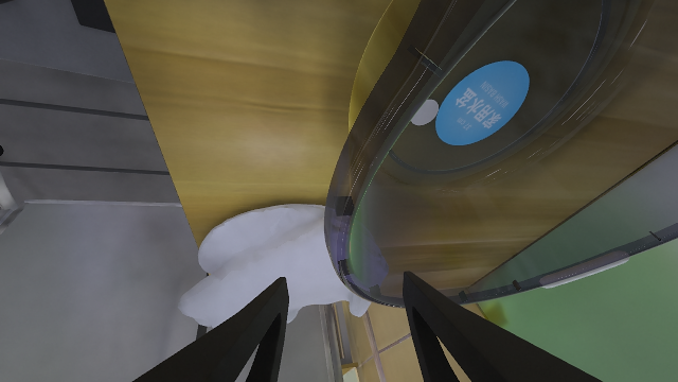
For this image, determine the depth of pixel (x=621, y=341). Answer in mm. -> 477 mm.
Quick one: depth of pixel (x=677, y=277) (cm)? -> 40.6 cm.
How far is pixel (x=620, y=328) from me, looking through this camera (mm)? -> 476 mm.
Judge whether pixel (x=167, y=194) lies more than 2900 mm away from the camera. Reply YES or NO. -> NO.
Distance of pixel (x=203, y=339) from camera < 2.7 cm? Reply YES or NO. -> NO.
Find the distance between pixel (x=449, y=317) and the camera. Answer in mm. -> 68 mm.
